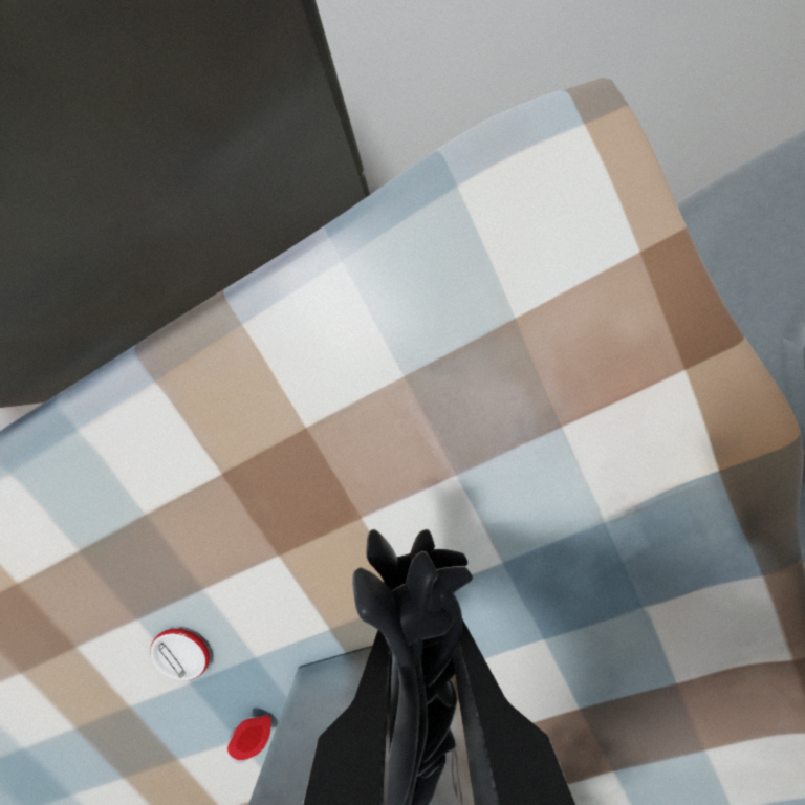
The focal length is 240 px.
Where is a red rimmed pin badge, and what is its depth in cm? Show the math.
Pixel: (168, 650)
Opposite edges: (150, 654), (209, 654)
Apparent size = 209 − 150 = 59 px
True size ≈ 4.3 cm
Depth = focal length × true size / apparent size = 240 × 4.3 / 59 = 17.5 cm
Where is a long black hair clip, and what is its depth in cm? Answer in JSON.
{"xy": [406, 621], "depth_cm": 5.6}
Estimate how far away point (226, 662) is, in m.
0.178
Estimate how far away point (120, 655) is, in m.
0.183
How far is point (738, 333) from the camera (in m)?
0.118
